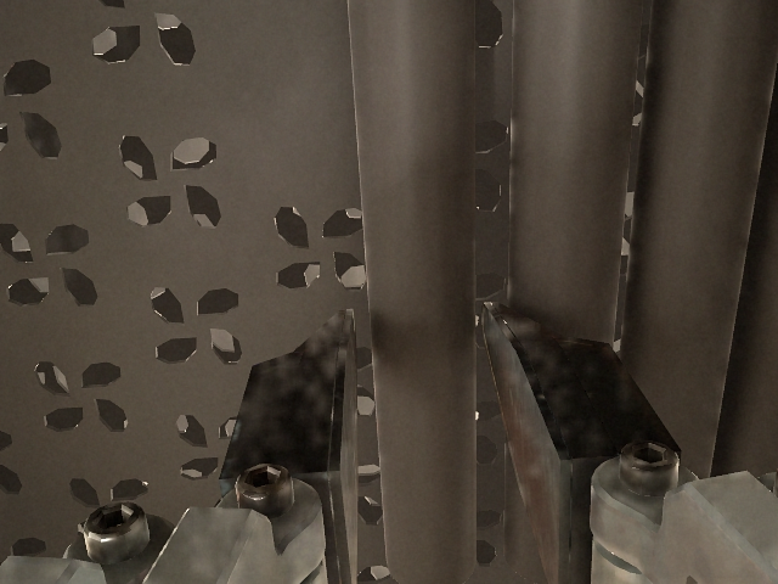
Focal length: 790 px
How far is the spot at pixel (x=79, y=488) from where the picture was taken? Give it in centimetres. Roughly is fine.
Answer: 21
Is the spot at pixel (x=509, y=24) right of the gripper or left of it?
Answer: right
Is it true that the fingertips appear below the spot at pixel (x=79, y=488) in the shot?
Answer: no
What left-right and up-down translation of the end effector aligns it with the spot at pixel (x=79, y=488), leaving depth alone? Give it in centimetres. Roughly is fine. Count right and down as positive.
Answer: -9, +7
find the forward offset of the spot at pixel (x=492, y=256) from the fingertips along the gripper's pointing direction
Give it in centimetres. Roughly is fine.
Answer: 1
